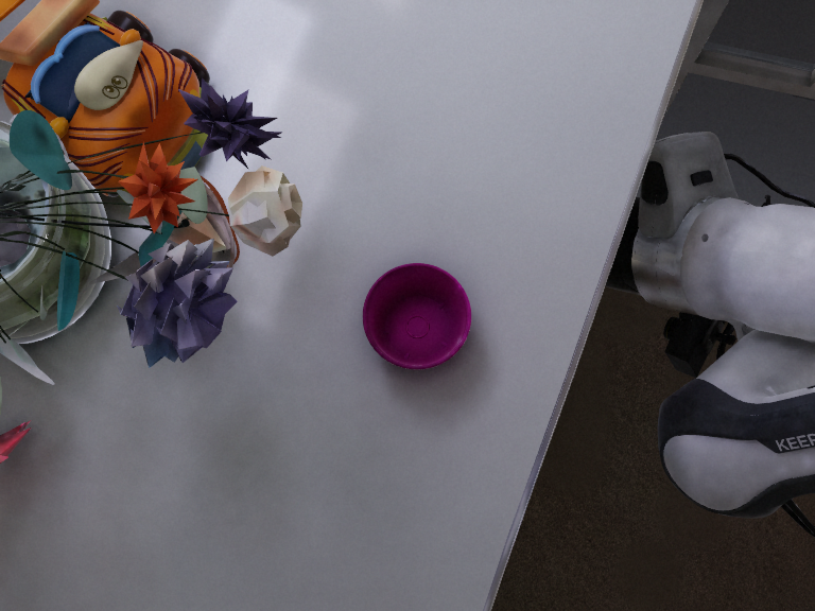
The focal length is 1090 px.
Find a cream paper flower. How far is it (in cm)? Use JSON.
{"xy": [263, 196], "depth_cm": 48.8}
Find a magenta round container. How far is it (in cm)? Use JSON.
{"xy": [436, 323], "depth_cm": 62.6}
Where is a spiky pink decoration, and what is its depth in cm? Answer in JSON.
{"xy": [10, 442], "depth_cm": 58.4}
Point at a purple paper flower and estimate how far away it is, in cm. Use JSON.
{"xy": [168, 321], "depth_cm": 51.8}
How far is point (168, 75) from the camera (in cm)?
61.7
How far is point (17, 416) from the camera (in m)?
0.623
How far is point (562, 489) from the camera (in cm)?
166.9
